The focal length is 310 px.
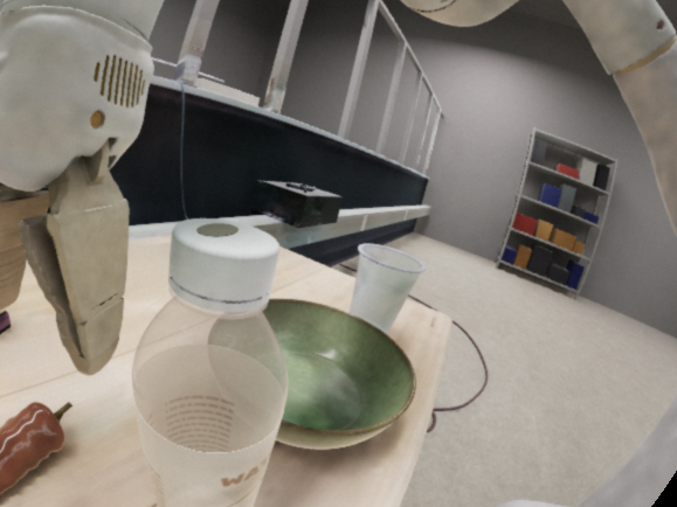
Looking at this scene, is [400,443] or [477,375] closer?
[400,443]

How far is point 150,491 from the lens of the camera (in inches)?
5.75

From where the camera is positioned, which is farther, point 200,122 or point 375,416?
point 200,122

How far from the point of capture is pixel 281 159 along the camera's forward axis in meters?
1.203

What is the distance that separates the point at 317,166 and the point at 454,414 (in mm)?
1234

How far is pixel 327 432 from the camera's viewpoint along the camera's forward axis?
19.1 centimetres

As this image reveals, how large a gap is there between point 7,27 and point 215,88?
145.5 centimetres

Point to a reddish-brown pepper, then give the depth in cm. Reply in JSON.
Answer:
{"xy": [25, 451], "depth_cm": 9.7}

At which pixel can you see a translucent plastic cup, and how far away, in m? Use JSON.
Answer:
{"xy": [382, 285], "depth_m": 0.412}

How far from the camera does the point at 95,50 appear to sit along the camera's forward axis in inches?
2.58

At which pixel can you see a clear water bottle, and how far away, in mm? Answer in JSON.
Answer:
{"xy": [220, 398], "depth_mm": 75}

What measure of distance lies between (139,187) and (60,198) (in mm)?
763

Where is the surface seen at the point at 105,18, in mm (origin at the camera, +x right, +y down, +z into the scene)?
(-82, -86, 66)

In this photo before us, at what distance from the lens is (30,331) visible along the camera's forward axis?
0.212 meters

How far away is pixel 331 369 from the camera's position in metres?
0.342

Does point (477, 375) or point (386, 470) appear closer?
point (386, 470)

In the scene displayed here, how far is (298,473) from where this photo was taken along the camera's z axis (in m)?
0.211

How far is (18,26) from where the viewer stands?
0.138ft

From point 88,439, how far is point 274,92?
1.102 metres

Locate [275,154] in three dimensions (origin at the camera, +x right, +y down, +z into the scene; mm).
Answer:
(-244, -389, 1159)
